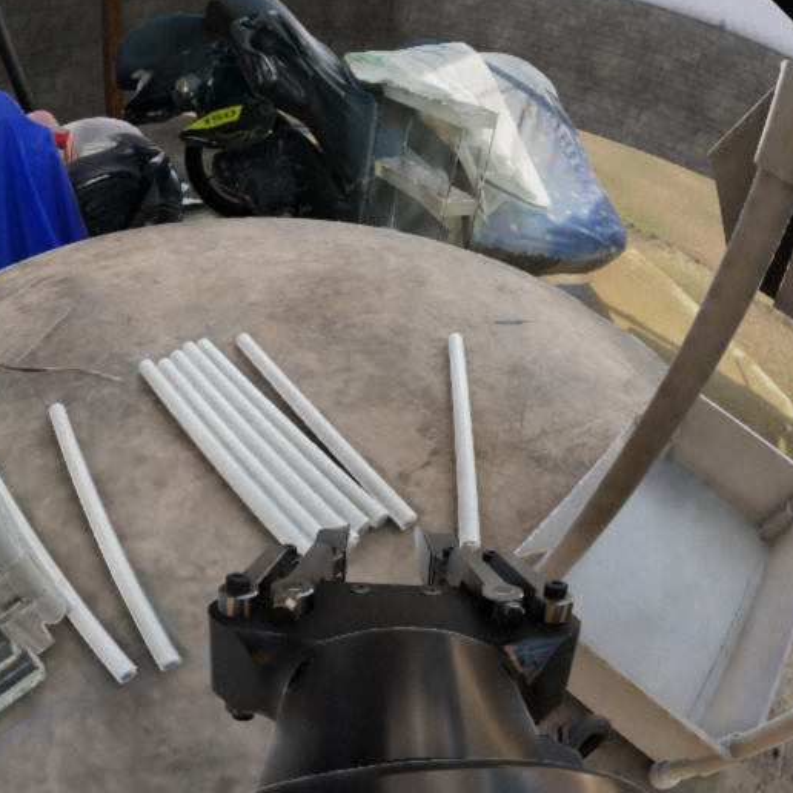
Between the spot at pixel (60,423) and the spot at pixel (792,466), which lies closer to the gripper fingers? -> spot at pixel (60,423)
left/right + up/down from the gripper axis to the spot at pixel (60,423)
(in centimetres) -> 25.2 to the left, 3.1 up
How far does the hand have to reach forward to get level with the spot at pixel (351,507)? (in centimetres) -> 11.3
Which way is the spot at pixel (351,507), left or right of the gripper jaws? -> left
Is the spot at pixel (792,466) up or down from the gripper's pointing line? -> down
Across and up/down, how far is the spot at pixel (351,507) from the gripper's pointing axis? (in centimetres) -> 1.8 to the left, 1.9 down
